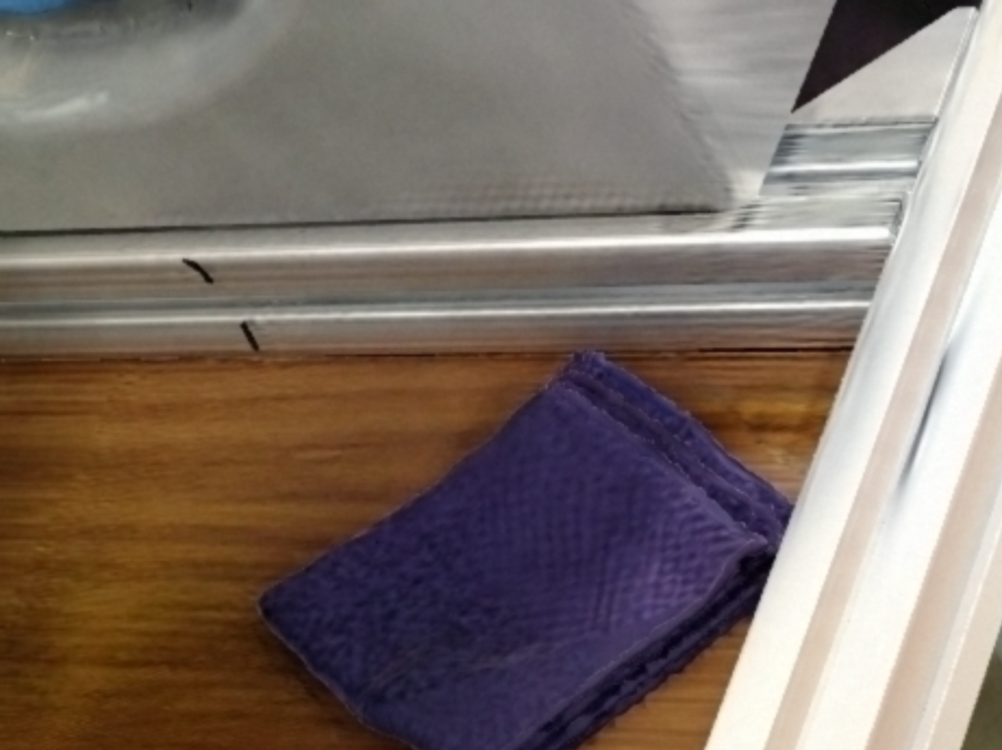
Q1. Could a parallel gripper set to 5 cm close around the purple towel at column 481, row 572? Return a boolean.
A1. False

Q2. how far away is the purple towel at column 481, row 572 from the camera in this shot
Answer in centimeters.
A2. Approximately 104.1 cm.

